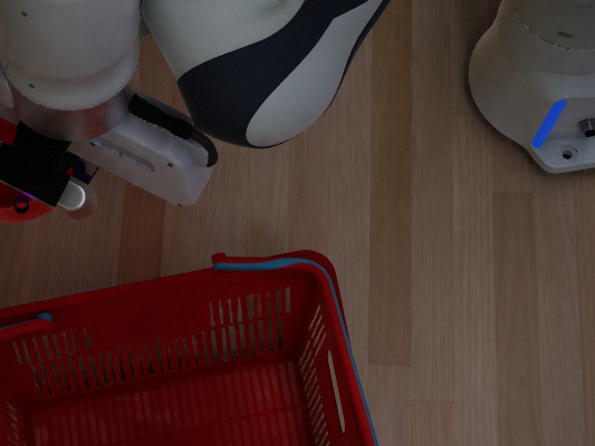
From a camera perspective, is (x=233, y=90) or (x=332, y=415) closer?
(x=233, y=90)

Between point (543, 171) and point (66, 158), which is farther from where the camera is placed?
point (543, 171)

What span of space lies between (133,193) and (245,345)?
0.171m

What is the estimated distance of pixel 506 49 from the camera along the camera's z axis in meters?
1.309

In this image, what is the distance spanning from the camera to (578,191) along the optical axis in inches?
54.21

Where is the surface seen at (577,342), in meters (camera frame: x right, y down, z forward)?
(0.234, 0.100, 1.318)

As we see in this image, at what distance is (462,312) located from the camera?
1.327 m

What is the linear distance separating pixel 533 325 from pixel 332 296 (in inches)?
9.32

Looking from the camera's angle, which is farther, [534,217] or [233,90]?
[534,217]

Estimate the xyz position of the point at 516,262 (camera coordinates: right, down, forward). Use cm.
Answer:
(18.7, 3.4, 134.7)

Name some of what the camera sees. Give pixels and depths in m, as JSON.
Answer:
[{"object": "red basket", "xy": [149, 413], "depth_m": 1.285}]

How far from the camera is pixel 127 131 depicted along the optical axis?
3.389 ft

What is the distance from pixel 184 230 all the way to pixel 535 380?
323mm

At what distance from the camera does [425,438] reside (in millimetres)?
1281

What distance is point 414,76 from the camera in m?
1.423

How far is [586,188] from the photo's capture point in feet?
4.521

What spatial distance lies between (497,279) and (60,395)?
37.9 cm

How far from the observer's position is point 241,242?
4.434 ft
